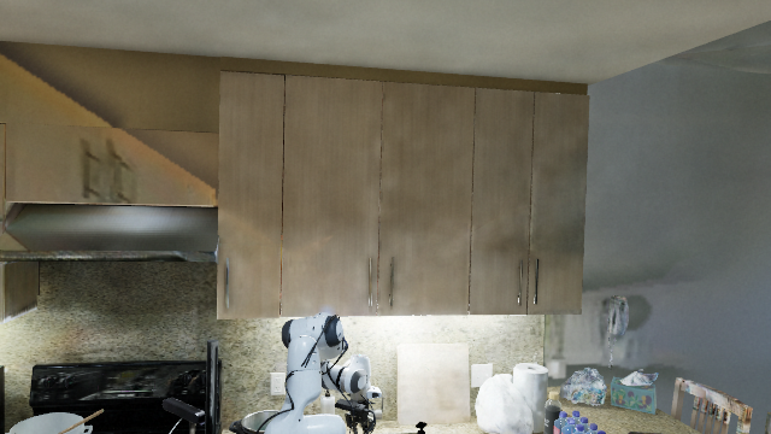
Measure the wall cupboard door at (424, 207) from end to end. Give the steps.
Real span ≈ 99.0 cm
Opposite edges: (422, 315), (428, 84)
Span in the image = √((428 − 422)² + (315 − 84)²) = 231 px
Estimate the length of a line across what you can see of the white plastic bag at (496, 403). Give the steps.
Real span ≈ 23.2 cm
Opposite edges: (476, 403), (526, 403)
Span in the image = 526 − 476 = 50 px
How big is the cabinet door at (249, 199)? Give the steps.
Real span ≈ 98.6 cm
Opposite edges: (248, 318), (252, 73)
Span in the image = √((252 − 248)² + (318 − 73)²) = 245 px
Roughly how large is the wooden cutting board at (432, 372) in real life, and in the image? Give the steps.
Real span ≈ 38.2 cm
Opposite edges: (432, 343), (434, 424)
Span in the image = √((434 − 432)² + (424 − 343)²) = 81 px
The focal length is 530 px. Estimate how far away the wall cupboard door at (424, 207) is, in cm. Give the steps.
Distance from the camera = focal length × real span / span in the image = 530 × 99.0 / 231 = 227.1 cm
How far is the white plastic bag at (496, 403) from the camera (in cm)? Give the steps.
Distance from the camera = focal length × real span / span in the image = 530 × 23.2 / 50 = 245.9 cm
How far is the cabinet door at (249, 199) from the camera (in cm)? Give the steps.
Distance from the camera = focal length × real span / span in the image = 530 × 98.6 / 245 = 213.3 cm
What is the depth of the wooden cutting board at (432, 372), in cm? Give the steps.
Distance from the camera = focal length × real span / span in the image = 530 × 38.2 / 81 = 250.0 cm
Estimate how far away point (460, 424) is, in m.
2.559
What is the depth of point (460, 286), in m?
2.301
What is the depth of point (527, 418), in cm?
243.9
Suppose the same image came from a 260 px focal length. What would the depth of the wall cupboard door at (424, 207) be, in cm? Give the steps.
Distance from the camera = focal length × real span / span in the image = 260 × 99.0 / 231 = 111.4 cm
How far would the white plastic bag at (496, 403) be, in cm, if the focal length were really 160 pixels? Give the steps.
Distance from the camera = focal length × real span / span in the image = 160 × 23.2 / 50 = 74.2 cm
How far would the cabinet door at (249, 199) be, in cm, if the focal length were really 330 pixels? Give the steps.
Distance from the camera = focal length × real span / span in the image = 330 × 98.6 / 245 = 132.8 cm
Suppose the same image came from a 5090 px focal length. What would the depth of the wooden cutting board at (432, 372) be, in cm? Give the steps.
Distance from the camera = focal length × real span / span in the image = 5090 × 38.2 / 81 = 2400.5 cm
